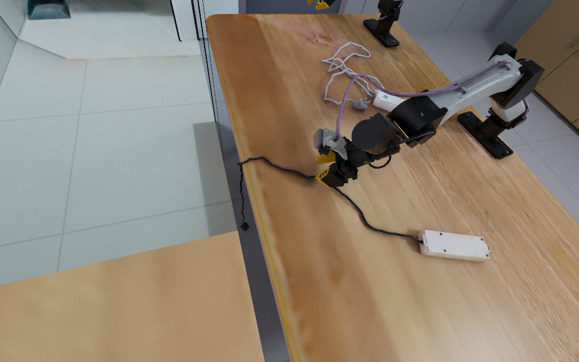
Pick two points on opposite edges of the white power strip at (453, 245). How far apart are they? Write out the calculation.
True span ≈ 5.9 cm
Edges: (452, 258), (455, 233)
Apparent span = √((455 − 452)² + (258 − 233)²) = 25 px
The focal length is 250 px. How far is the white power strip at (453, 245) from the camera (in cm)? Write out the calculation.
Distance = focal length × true span / apparent span = 250 × 5.9 / 25 = 59.0 cm
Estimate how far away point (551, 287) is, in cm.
61.0
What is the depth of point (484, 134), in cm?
82.8
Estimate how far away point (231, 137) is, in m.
1.652
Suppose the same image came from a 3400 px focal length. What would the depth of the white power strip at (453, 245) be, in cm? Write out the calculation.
Distance = focal length × true span / apparent span = 3400 × 5.9 / 25 = 802.4 cm
